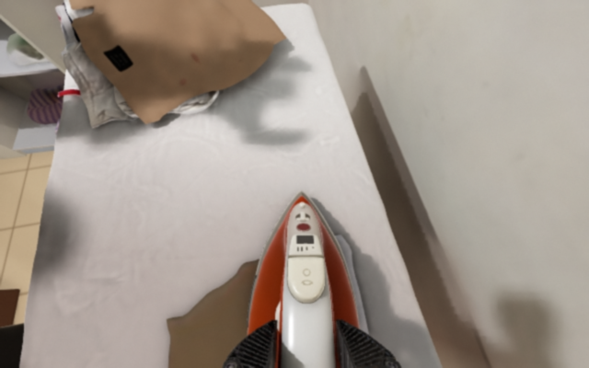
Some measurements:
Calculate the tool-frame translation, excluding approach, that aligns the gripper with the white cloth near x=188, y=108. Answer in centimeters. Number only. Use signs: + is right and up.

(-17.6, 23.9)

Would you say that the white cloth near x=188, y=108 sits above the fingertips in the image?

yes

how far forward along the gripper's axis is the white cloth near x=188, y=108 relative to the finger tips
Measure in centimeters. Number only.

18.4

